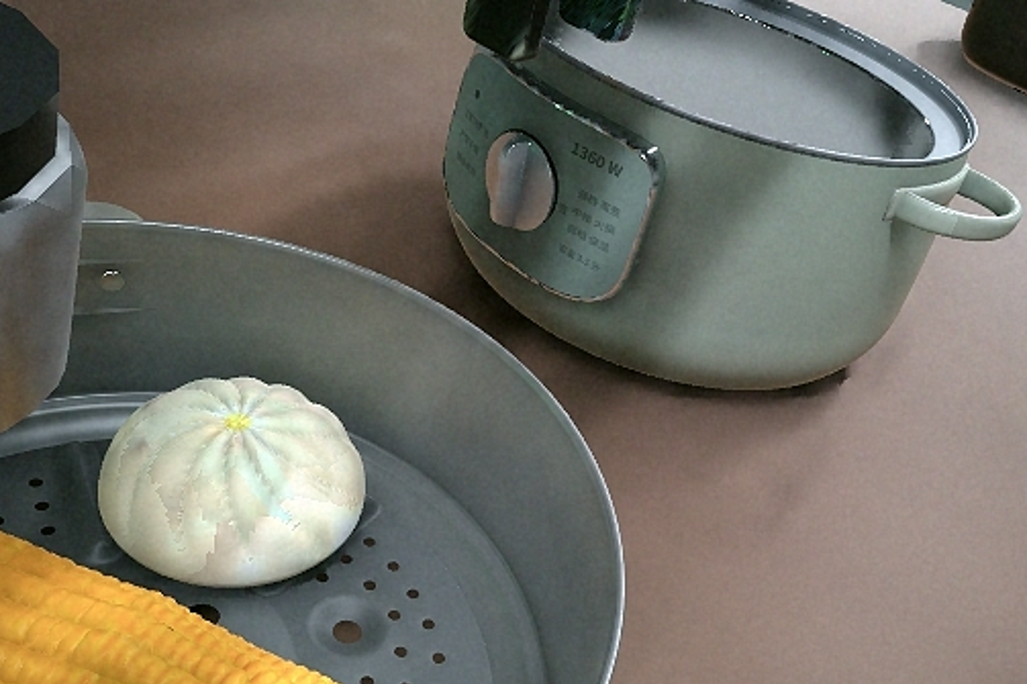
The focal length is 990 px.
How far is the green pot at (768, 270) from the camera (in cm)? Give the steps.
Actual span ≈ 25.8 cm
Edges: (445, 194), (1012, 194)
Span in pixels = 1012 − 445 = 567 px
Distance from the camera = focal length × actual span ÷ span in pixels = 990 × 25.8 ÷ 567 = 45.0 cm
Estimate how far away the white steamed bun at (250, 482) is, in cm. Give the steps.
Actual span ≈ 8.1 cm
Edges: (98, 482), (365, 482)
Span in pixels = 365 − 98 = 267 px
Distance from the camera = focal length × actual span ÷ span in pixels = 990 × 8.1 ÷ 267 = 30.0 cm
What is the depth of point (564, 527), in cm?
29.9
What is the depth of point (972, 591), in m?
0.41
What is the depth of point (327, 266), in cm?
33.3
